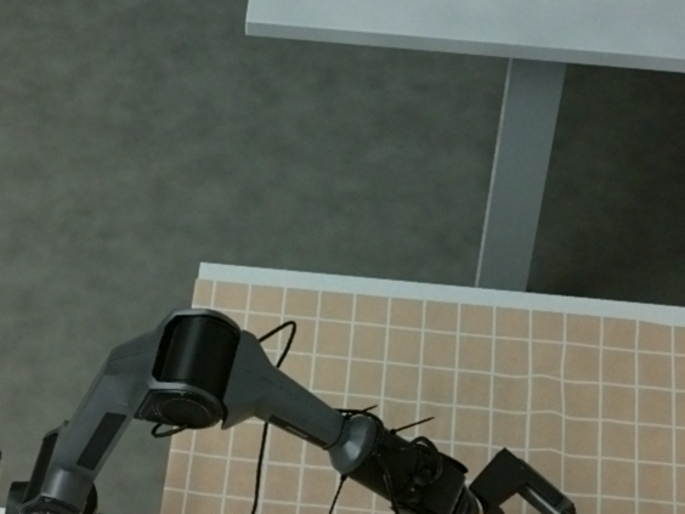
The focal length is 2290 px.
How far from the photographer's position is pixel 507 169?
313.7 centimetres

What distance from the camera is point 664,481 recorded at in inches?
95.84

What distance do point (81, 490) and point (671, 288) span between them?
1553 millimetres

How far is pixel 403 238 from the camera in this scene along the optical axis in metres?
3.57

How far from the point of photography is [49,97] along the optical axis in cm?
371.9

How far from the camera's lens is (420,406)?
97.58 inches

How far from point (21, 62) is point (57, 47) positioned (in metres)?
0.07

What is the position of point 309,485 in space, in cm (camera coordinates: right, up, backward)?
(-3.5, -24.1, -241.1)

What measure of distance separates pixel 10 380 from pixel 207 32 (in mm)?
764

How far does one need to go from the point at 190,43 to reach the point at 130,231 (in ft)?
1.34

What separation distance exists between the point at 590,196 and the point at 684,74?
1.035ft

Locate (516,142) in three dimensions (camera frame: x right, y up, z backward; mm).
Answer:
(234, 154, -3092)

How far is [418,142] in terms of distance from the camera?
12.120 ft

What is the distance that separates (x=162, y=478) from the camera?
328.6 centimetres

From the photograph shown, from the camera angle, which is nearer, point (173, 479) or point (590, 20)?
point (173, 479)

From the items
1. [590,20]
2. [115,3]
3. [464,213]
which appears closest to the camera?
[590,20]

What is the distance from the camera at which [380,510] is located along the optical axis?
2396 mm

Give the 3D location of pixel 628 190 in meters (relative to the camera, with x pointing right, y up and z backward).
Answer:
(0.454, 0.106, -3.653)

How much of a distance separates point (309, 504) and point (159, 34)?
157.6 centimetres

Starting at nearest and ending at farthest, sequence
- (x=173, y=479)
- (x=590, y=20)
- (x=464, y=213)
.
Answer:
1. (x=173, y=479)
2. (x=590, y=20)
3. (x=464, y=213)

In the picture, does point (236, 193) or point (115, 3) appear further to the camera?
point (115, 3)

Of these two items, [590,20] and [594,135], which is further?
[594,135]

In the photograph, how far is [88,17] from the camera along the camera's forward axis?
12.570ft
